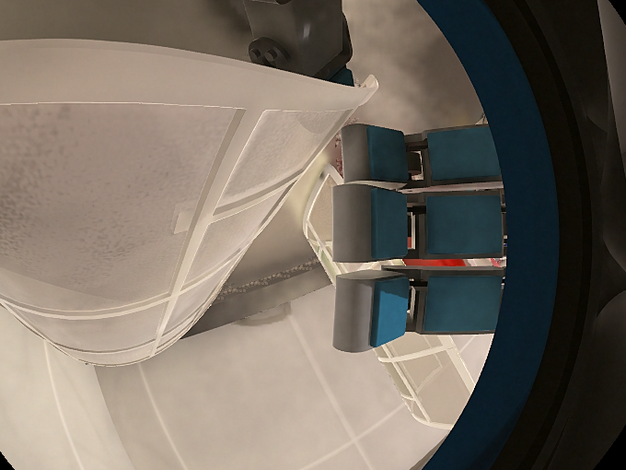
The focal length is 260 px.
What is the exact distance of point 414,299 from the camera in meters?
0.098

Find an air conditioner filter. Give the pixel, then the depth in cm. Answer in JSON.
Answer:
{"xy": [132, 217], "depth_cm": 4.8}

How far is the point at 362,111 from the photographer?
0.208m

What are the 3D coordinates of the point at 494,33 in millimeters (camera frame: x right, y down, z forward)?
(22, -23, 19)

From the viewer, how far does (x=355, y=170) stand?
99mm

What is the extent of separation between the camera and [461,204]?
87 millimetres

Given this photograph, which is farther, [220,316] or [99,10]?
[220,316]

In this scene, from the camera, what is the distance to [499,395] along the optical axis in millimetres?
15

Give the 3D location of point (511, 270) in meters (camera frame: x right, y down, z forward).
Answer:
(0.013, 0.002, 0.014)

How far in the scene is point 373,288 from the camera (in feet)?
0.260

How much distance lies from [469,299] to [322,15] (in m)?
0.112

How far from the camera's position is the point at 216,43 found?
10.5 centimetres

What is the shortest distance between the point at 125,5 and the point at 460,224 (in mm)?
172

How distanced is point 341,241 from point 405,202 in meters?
0.029

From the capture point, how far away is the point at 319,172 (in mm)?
261

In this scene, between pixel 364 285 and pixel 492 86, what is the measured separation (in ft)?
0.226

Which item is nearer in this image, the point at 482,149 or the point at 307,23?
the point at 307,23
